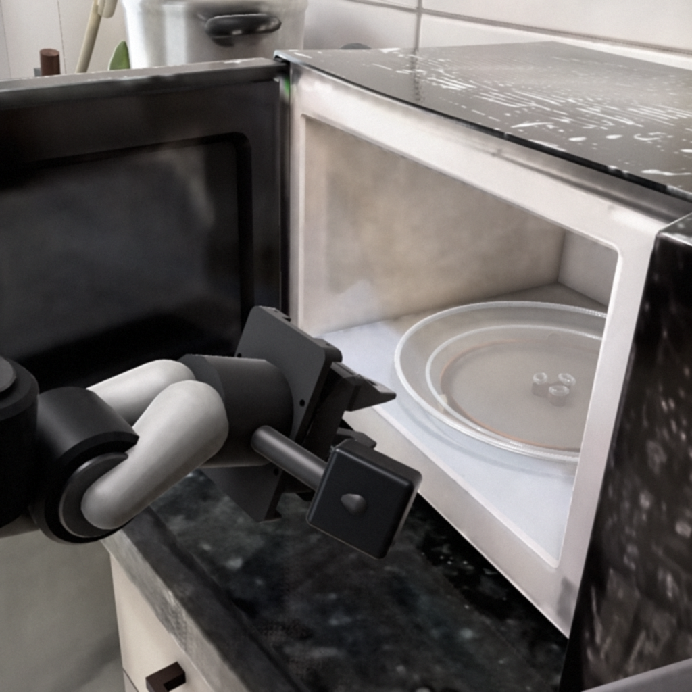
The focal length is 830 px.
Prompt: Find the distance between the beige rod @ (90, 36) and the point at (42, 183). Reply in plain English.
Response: Taking depth into account, the beige rod @ (90, 36) and the point at (42, 183) are 117.2cm apart.

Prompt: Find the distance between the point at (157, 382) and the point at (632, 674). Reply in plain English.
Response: Taking depth into account, the point at (157, 382) and the point at (632, 674) are 25.3cm apart.

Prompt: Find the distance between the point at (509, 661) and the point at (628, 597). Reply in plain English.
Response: Taking depth into account, the point at (509, 661) and the point at (628, 597) are 13.7cm apart.

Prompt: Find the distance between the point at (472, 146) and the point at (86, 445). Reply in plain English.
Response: Taking depth into account, the point at (472, 146) and the point at (86, 445) are 24.8cm apart.

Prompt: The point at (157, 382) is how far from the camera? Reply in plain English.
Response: Along the camera's viewing axis, the point at (157, 382) is 39.8cm out.

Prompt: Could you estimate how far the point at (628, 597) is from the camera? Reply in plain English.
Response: The distance from the camera to the point at (628, 597) is 35.6cm.

